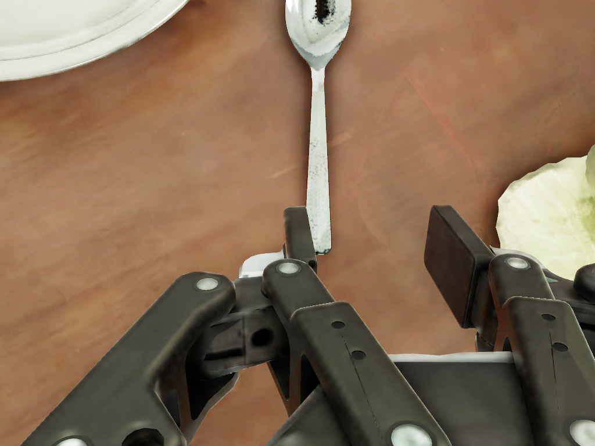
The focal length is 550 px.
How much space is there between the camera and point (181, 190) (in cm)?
23.3

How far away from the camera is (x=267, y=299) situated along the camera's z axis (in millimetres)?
125

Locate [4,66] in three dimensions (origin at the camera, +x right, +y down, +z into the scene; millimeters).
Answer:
(-104, -56, 195)

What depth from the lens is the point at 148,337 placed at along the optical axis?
0.102 m

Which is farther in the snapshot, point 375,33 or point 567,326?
point 375,33

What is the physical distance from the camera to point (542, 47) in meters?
0.260

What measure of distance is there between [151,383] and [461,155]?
194 mm

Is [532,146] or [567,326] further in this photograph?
[532,146]

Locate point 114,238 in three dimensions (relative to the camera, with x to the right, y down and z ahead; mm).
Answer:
(-76, 7, 228)

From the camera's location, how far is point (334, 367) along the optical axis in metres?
0.088

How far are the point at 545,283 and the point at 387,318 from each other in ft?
0.384

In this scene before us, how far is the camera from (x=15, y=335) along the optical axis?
218 mm

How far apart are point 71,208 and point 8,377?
71mm

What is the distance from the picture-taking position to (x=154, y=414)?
3.35 inches

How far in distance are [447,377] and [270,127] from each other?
0.544 ft

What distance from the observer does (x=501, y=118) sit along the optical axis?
25.3 cm

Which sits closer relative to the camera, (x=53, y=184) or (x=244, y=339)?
(x=244, y=339)
